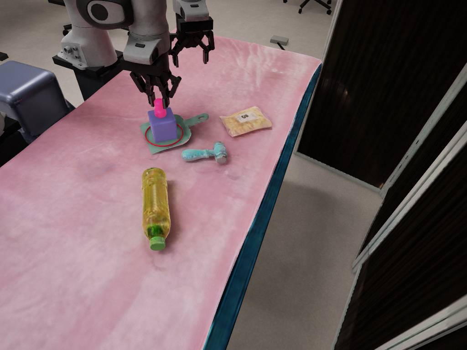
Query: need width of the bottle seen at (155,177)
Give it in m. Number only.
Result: 0.058
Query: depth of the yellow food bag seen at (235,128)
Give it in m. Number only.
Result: 0.946
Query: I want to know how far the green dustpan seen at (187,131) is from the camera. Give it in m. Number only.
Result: 0.929
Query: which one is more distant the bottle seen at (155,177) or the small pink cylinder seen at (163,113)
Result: small pink cylinder
